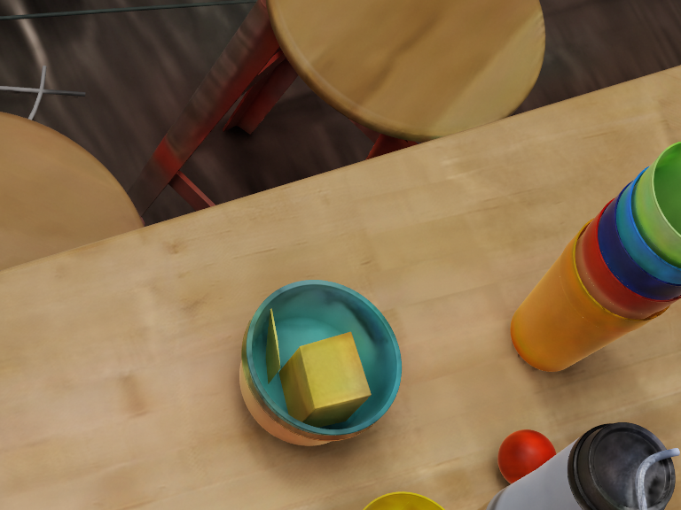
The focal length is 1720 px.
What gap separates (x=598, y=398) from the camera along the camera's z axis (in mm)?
1413

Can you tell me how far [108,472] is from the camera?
48.92 inches

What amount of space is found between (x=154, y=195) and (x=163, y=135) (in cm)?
30.2

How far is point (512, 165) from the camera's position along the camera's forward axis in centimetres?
148.3

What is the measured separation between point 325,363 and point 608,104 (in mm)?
440

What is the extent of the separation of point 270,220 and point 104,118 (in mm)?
1188

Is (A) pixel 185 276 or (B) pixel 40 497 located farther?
(A) pixel 185 276

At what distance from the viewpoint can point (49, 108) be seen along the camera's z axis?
2.493 metres

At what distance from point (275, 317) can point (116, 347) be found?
12.2cm

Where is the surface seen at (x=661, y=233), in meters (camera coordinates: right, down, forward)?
(0.221, -0.015, 1.187)

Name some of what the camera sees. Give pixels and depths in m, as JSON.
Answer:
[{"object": "navy cup", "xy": [610, 246], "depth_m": 1.239}, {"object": "teal-blue cup", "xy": [664, 270], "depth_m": 1.212}, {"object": "yellow block", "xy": [331, 398], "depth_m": 1.248}, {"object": "red cup", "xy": [587, 249], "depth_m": 1.269}, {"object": "thin yellow slab", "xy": [270, 345], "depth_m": 1.288}]

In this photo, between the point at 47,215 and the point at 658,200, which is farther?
the point at 47,215

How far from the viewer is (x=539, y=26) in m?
1.973

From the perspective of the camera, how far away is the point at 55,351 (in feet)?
4.159

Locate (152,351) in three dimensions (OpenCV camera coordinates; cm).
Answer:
(-14.1, 7.2, 129.5)

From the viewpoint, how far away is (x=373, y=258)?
139.6 cm

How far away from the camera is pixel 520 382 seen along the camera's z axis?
4.572ft

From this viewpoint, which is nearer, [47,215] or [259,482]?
[259,482]
